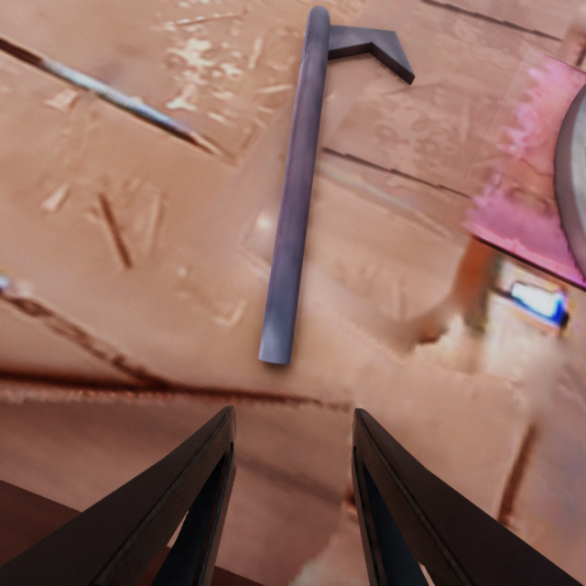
Point column 389, row 48 is at a depth of 19.2 cm.
Along the camera's viewing axis, point column 358, row 34 is 19.4 cm out.
Of the two, point column 70, row 530 and point column 370, row 558, the one nearest the camera is point column 70, row 530.
The distance between the camera and point column 570, row 203 comes out to 17.1 cm.
Measured point to point, point column 358, row 34 and point column 101, row 543 are 30.6 cm apart.
Comparing point column 101, row 543 with point column 371, row 479, the nearer to the camera is point column 101, row 543.
